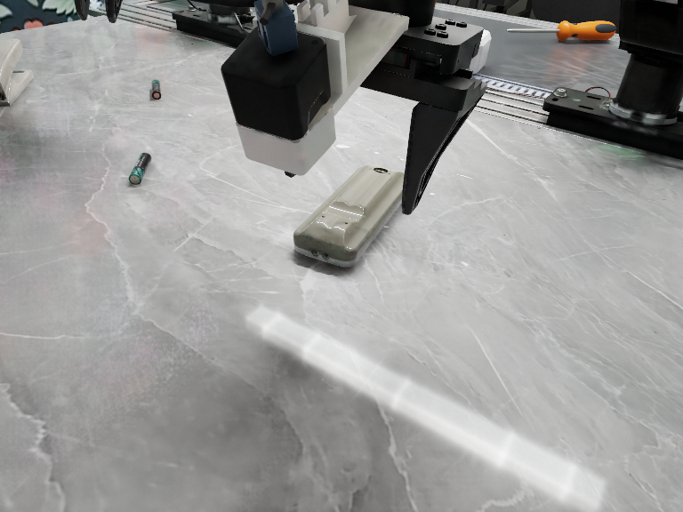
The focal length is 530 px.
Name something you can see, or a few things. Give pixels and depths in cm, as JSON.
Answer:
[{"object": "beige remote control", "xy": [331, 232], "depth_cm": 36.6}, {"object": "orange screwdriver", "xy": [595, 27], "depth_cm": 92.6}]

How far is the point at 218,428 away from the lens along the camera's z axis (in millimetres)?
258

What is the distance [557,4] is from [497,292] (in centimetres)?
195.8

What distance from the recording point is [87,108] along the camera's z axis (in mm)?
580

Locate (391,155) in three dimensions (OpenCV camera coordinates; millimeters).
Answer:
(50, -100, 528)

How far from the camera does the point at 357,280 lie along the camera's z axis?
358 mm

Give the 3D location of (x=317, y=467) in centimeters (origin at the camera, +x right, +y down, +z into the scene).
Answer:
(-1.1, 9.7, 24.4)

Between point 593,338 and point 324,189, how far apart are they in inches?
9.53

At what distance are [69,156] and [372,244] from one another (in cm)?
29.7

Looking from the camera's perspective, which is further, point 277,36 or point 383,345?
point 383,345

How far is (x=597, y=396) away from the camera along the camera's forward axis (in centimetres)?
28.7

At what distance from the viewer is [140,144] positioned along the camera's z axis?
51.3 cm

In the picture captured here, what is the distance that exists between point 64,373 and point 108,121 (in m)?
0.35

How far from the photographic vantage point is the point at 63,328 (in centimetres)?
30.8

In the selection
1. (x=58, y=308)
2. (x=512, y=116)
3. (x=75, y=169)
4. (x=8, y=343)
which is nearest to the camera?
(x=8, y=343)

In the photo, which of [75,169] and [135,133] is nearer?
[75,169]

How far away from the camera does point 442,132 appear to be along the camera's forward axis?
0.25 meters

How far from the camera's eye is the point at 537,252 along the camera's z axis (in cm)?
39.9
